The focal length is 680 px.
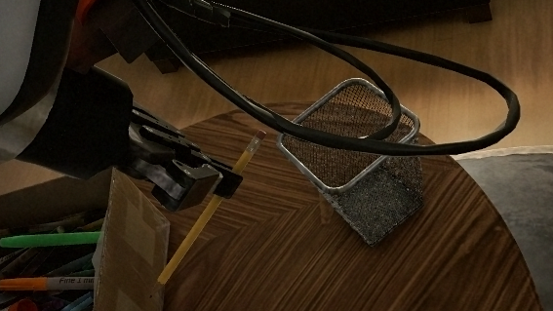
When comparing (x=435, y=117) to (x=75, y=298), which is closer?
(x=75, y=298)

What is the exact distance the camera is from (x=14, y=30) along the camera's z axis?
236 millimetres

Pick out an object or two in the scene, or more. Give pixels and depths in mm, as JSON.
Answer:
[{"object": "marker", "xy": [89, 285], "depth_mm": 646}, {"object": "green highlighter", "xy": [53, 240], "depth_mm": 668}, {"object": "grey mesh penholder", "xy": [384, 222], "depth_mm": 623}, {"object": "yellow pencil", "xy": [177, 256], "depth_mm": 548}]

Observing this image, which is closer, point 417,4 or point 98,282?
point 98,282

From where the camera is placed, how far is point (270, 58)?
2363mm

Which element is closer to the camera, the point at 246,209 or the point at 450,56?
the point at 246,209

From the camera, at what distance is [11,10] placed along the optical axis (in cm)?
23.1

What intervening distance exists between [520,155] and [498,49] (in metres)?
0.820

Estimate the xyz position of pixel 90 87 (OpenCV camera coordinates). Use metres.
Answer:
(-0.112, -0.041, 0.410)

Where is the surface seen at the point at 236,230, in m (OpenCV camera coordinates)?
(-0.041, 0.076, 0.688)

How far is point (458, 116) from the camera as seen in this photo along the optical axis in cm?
188.8

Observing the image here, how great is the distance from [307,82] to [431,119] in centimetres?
46.9

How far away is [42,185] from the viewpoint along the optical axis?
68.1cm

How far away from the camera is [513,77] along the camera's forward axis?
6.219 feet

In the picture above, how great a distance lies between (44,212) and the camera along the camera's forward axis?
0.714m

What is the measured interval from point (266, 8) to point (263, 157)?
1514 mm

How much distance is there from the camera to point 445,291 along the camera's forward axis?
1.843ft

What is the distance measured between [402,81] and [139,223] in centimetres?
151.1
